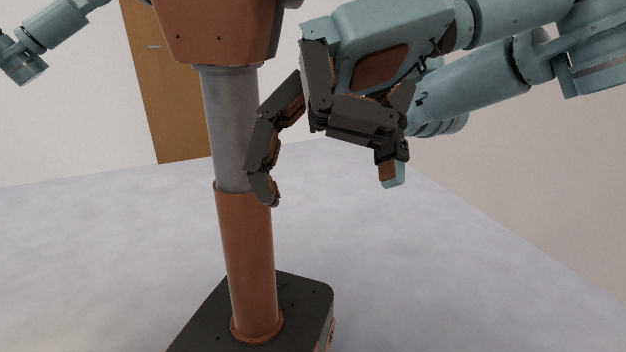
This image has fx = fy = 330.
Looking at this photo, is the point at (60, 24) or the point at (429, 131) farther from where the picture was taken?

the point at (60, 24)

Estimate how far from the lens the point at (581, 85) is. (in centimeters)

31.0 centimetres

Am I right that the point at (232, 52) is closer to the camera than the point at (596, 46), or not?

no

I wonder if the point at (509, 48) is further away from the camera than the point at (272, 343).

no

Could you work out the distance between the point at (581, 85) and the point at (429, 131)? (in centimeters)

20.8 centimetres

